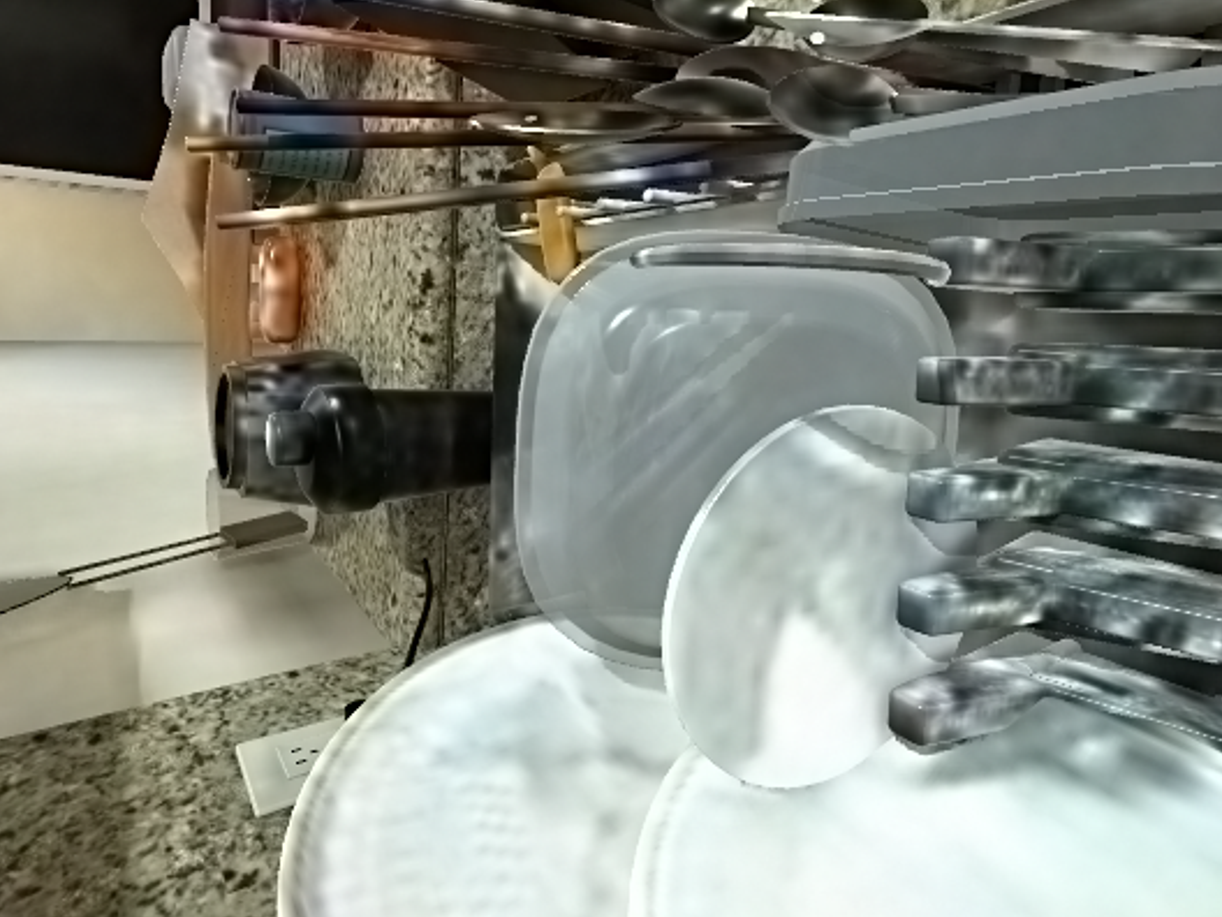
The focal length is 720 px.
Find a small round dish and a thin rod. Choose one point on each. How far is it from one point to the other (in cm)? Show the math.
Small round dish: at (797, 566), depth ≈ 22.9 cm
Thin rod: at (512, 12), depth ≈ 25.0 cm
Difference across the image ≈ 20.7 cm
Depth difference = 25.0 − 22.9 = 2.1 cm
Straight-line distance = √(difference across the image² + depth difference²) = √(20.7² + 2.1²) = 20.8 cm
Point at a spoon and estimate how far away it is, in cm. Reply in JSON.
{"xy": [734, 98], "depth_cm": 19.7}
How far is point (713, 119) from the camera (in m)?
0.220
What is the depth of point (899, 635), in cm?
25.2
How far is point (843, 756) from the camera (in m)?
0.250
